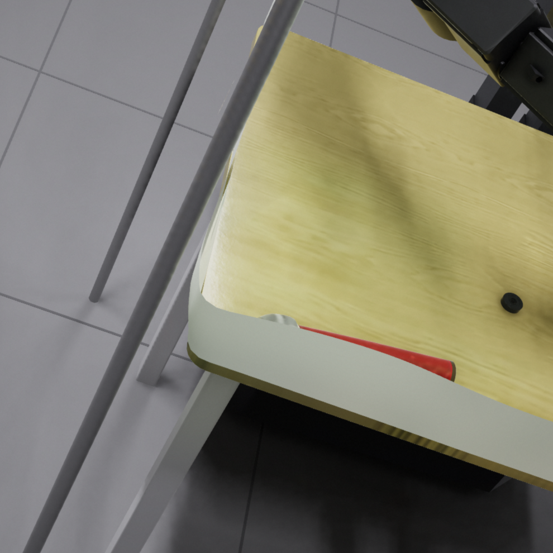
**depth from camera for the spot at pixel <58, 391>**
Roughly 2.22 m.

**How far does the camera sit from the spot at pixel <165, 6>?**
The camera is 3.00 m from the spot at pixel <165, 6>.

**Assess if the black wheel at <514, 305> is at a larger distance from the camera than the spot at pixel <43, 356>. Reply YES or NO.**
NO

**camera to the spot at pixel <120, 470> distance pls**
The camera is 2.17 m from the spot at pixel <120, 470>.

**Give me the range from the camera to the spot at pixel <375, 495>.**
Maybe 2.33 m.

